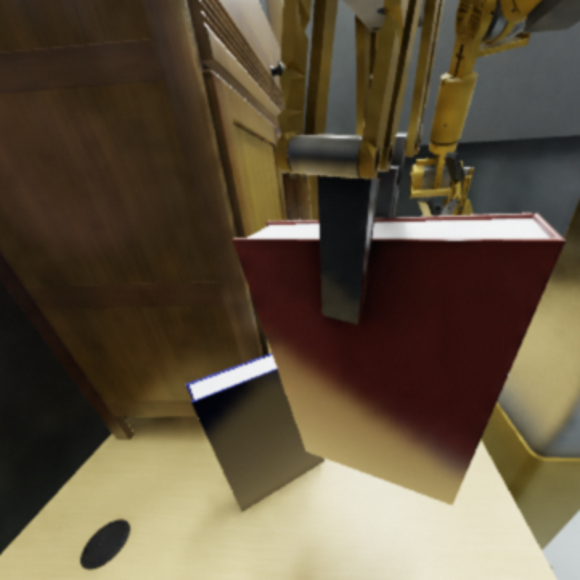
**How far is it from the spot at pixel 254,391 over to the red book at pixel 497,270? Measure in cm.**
approx 28.4 cm

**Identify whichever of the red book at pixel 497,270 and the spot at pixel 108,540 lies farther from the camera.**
The spot at pixel 108,540, by depth.

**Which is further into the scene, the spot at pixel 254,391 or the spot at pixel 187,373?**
the spot at pixel 187,373

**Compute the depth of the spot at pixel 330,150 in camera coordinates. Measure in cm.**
It's 7.6 cm away.

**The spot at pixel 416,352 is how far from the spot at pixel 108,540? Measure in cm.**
Just about 54.3 cm.

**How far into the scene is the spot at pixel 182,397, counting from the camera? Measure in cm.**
Its depth is about 47.0 cm.

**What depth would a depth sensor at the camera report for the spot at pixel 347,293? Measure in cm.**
Somewhere near 12.2 cm.

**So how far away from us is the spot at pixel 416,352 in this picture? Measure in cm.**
Roughly 12.9 cm.

